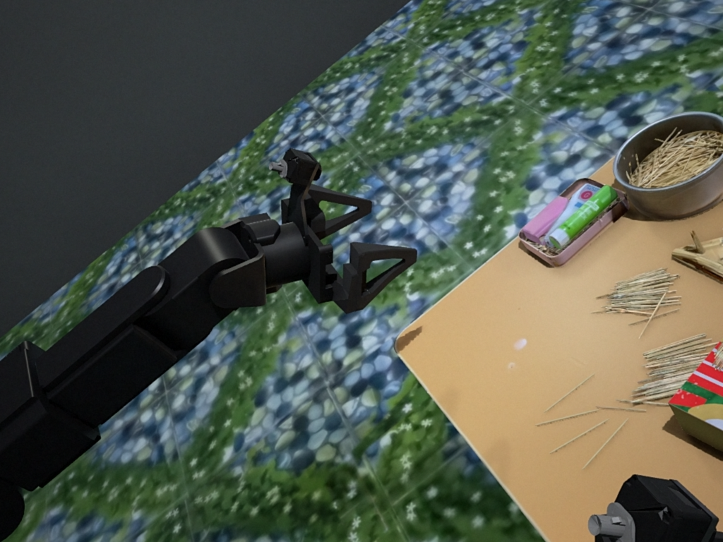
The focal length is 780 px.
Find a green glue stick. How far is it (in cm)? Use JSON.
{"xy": [592, 203], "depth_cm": 82.4}
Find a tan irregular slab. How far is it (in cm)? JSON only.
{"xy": [696, 255], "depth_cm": 73.5}
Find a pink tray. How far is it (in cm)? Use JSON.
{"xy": [570, 252], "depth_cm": 82.7}
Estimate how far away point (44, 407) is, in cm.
68.8
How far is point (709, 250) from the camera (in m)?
0.73
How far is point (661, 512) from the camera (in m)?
0.28
